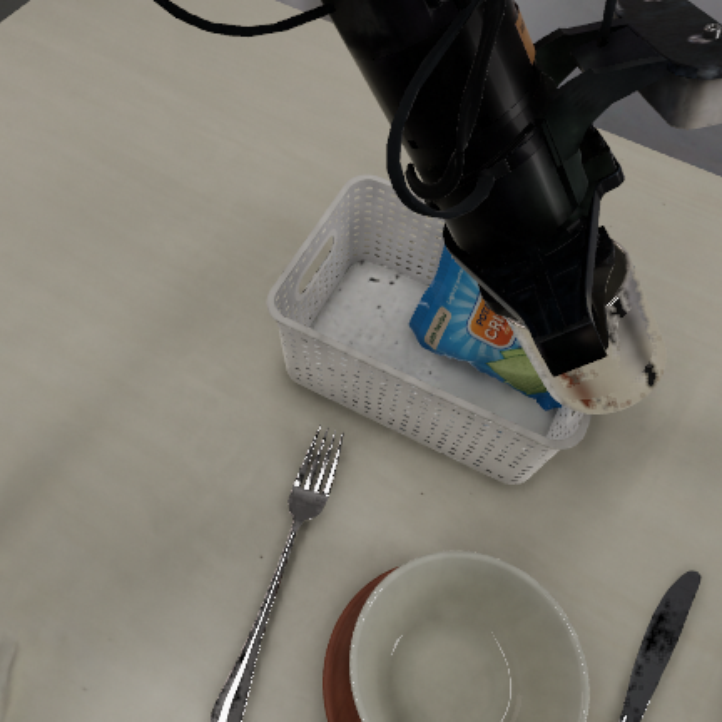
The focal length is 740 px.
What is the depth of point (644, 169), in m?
0.68
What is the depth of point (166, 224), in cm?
64.2
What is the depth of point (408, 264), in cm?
60.0
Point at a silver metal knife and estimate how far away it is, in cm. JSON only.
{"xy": [664, 617], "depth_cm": 47.4}
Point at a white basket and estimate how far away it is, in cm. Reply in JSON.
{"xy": [341, 338], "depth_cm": 58.1}
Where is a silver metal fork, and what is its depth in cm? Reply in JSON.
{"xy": [241, 681], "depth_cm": 45.2}
